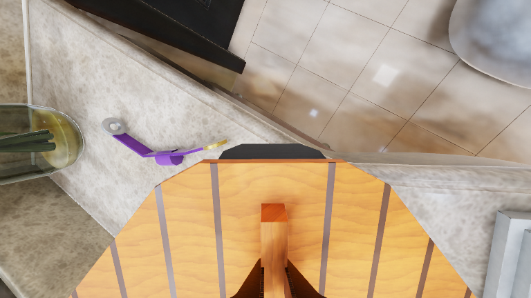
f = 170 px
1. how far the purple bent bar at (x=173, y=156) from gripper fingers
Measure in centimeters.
20.8 centimeters from the fingertips.
